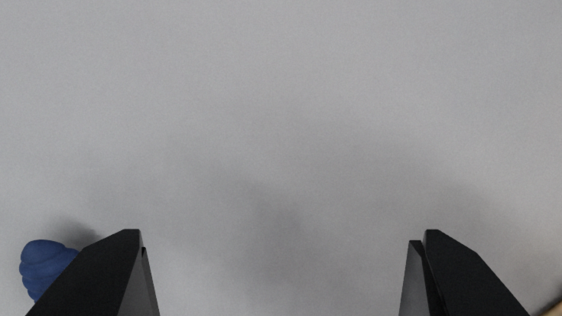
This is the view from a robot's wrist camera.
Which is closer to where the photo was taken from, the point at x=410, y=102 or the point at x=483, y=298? the point at x=483, y=298
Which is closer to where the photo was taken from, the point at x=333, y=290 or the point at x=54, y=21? the point at x=54, y=21
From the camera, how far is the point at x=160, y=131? 14.0 cm
